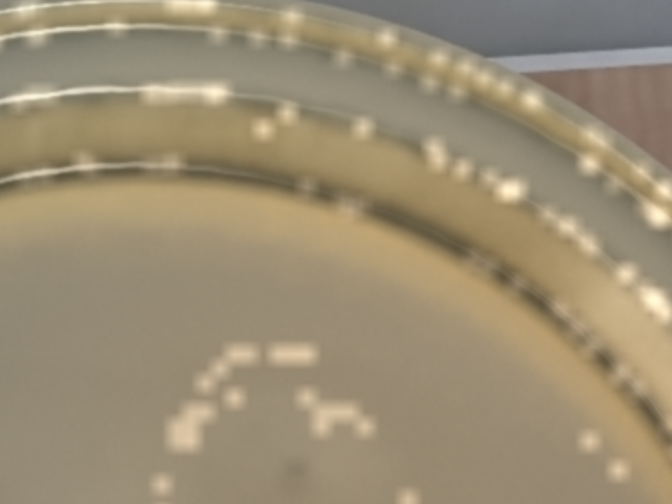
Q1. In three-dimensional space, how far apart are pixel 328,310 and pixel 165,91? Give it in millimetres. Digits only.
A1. 30

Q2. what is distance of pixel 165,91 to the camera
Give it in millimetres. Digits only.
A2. 359

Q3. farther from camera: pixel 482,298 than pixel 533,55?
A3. No.

